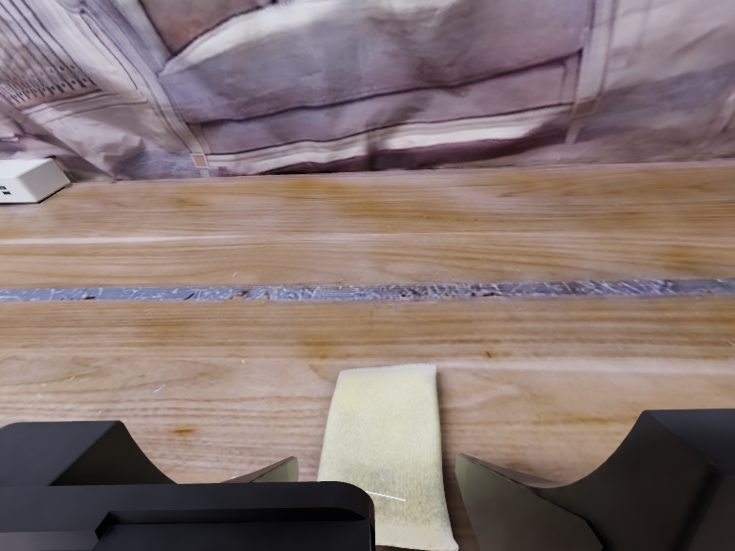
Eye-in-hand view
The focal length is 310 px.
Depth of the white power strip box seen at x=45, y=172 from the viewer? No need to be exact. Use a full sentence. From where the picture was taken, the white power strip box seen at x=45, y=172 is about 20 in away.
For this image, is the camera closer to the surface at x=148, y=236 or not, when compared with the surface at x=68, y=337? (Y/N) N
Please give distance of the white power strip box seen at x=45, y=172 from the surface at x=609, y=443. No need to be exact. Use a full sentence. The real-world distance between the white power strip box seen at x=45, y=172 and the surface at x=609, y=443 is approximately 32 in.
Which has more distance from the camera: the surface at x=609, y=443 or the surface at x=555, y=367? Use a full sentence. In terms of distance to the camera, between the surface at x=555, y=367 and the surface at x=609, y=443 the larger belongs to the surface at x=555, y=367.
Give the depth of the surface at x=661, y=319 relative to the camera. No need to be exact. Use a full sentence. The range from the camera to the surface at x=661, y=319 is 10 in.
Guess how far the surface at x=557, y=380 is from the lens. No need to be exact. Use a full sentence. By my estimate, the surface at x=557, y=380 is 9 in from the camera.
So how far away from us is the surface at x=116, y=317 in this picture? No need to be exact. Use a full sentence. The distance between the lens and the surface at x=116, y=317 is 12 in.
